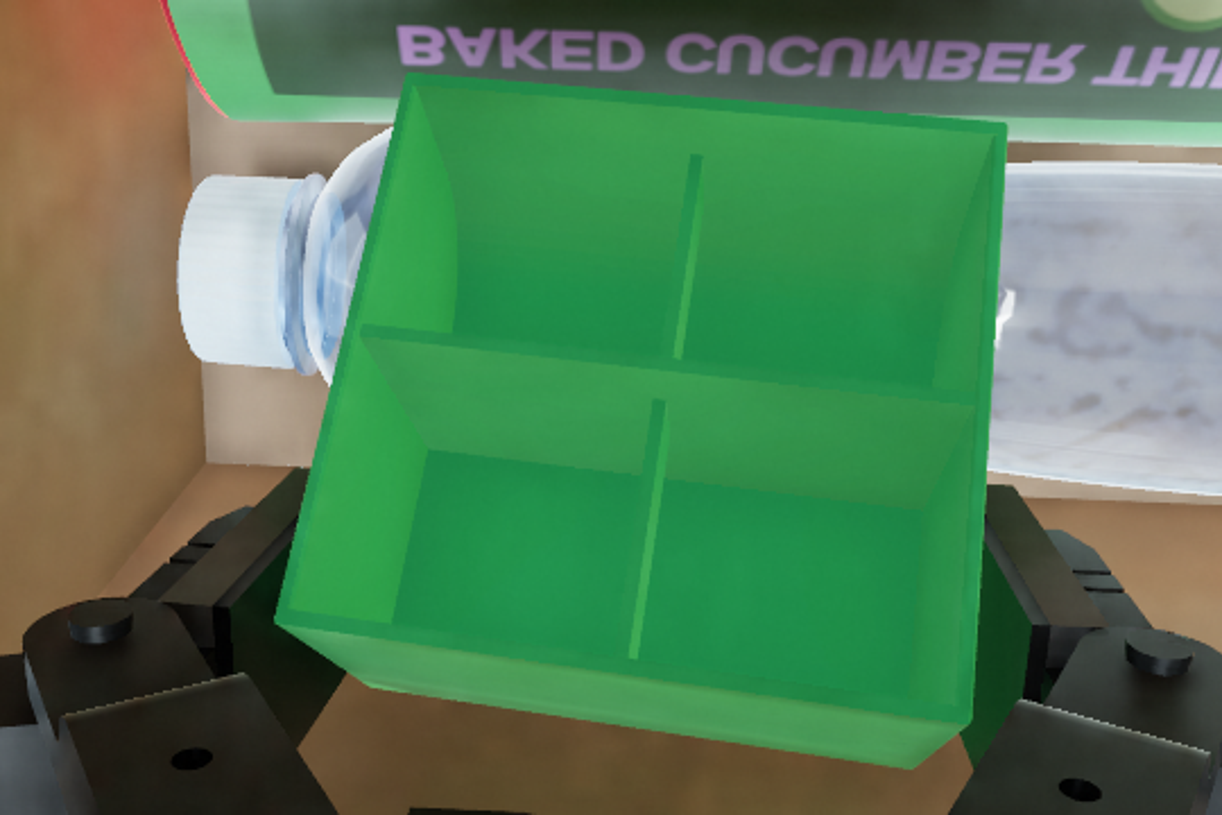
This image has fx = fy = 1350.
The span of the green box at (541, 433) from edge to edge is 64 mm.
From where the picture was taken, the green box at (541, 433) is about 156 mm away.
